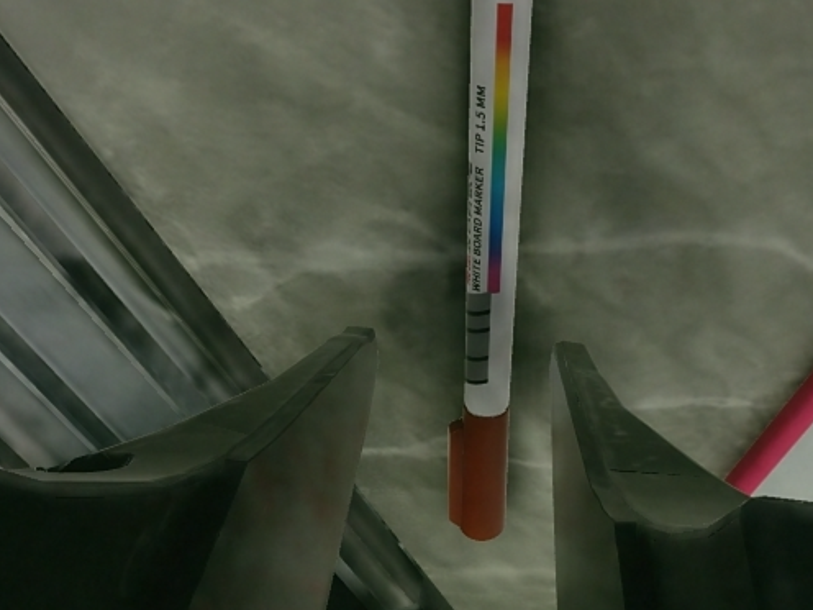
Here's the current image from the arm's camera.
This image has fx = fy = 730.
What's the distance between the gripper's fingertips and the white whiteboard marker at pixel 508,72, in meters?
Looks like 0.051m.
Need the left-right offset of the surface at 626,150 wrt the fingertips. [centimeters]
Should be 3.2cm right.
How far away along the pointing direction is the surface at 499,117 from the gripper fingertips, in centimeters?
Estimated 1.8cm.
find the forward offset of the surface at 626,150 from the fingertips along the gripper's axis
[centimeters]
It's 2.5cm.
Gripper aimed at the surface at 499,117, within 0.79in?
no
